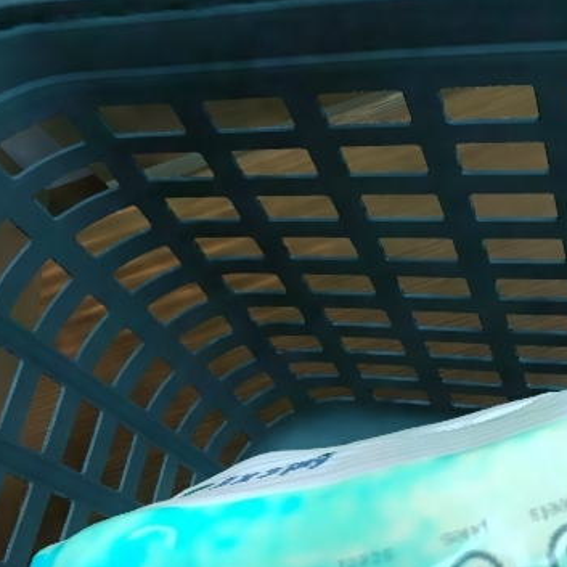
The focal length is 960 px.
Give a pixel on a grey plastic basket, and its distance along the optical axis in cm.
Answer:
(275, 23), 24.2 cm

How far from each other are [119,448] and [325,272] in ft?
0.739

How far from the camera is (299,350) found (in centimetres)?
39.6

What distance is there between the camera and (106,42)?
264mm

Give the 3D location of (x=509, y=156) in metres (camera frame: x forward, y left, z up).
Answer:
(0.513, -0.124, 0.070)

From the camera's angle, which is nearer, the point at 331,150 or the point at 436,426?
the point at 436,426

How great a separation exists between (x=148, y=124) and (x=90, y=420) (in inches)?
6.56

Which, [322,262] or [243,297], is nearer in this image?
[322,262]

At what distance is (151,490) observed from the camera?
1.637 feet

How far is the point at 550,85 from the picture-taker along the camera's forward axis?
233 mm

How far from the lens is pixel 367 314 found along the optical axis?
1.643ft

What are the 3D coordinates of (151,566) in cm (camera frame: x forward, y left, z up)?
(7.5, 1.0, -2.1)

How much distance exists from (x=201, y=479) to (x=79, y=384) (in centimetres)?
9.1

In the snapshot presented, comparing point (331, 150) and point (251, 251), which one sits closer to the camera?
point (331, 150)

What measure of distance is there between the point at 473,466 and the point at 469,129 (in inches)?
7.66

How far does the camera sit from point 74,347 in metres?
0.560

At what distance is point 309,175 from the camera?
11.47 inches

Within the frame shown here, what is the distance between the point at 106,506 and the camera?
1.187ft
